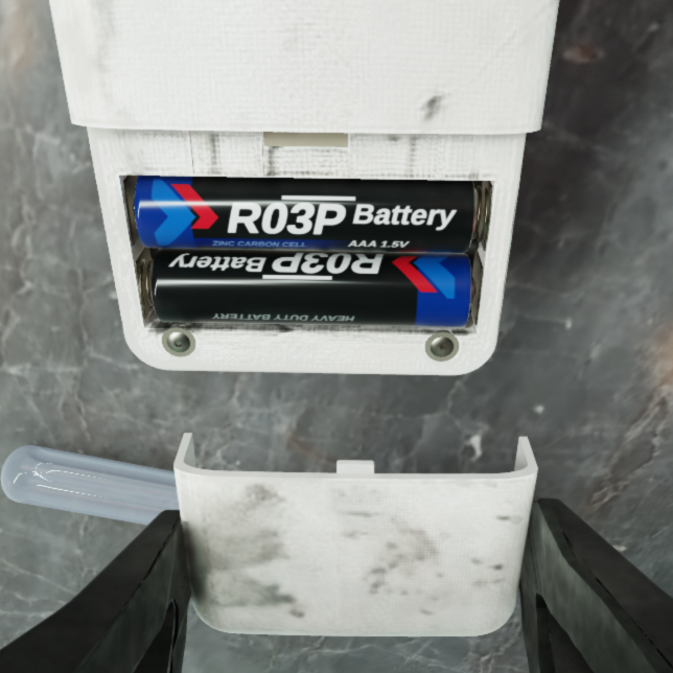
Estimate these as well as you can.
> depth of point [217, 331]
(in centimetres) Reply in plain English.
The estimated depth of point [217, 331] from the camera is 10.5 cm.
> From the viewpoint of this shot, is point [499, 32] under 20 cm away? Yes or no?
yes
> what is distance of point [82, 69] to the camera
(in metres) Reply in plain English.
Point [82, 69] sits 0.085 m from the camera.
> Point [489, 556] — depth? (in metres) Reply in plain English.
From the lens, point [489, 556] is about 0.118 m away.
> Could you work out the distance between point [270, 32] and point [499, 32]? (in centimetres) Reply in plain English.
Measured in 3D, the distance from point [270, 32] to point [499, 32] is 2.4 cm.
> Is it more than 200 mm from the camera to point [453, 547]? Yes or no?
no
